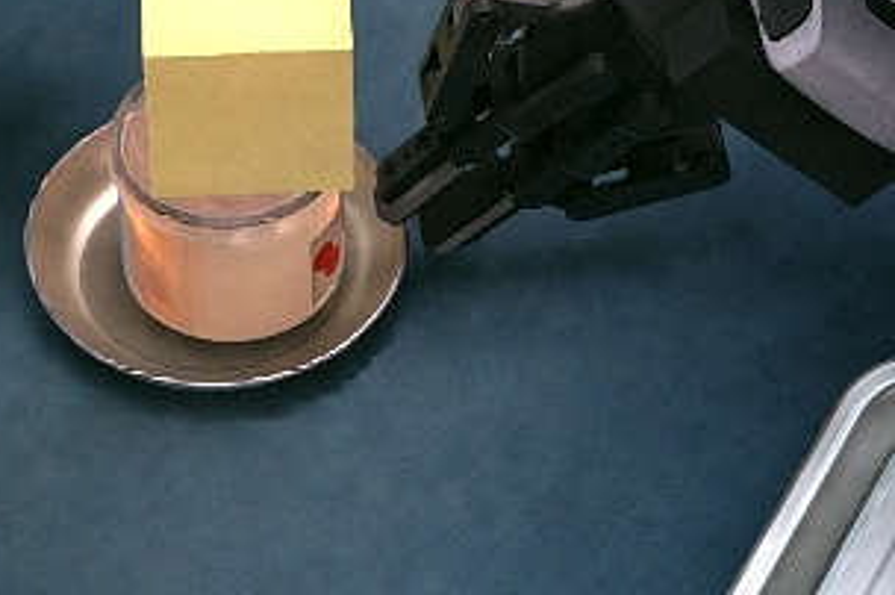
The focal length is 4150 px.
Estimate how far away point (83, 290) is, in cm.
147.9
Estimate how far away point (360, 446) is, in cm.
142.6
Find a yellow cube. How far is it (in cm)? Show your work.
Location: (251, 75)
Endpoints: (141, 54), (352, 45)
Size in the image = sqrt((352 - 141)**2 + (54 - 45)**2) = 211 px
True size ~ 6.9 cm
Distance from the camera = focal length * true size / size in the image = 4150 * 6.9 / 211 = 135.7 cm
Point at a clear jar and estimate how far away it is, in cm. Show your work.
Location: (175, 281)
Endpoints: (123, 268), (344, 265)
Size in the image = sqrt((344 - 123)**2 + (268 - 265)**2) = 221 px
True size ~ 7.8 cm
Distance from the camera = focal length * true size / size in the image = 4150 * 7.8 / 221 = 146.5 cm
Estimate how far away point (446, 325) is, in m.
1.461
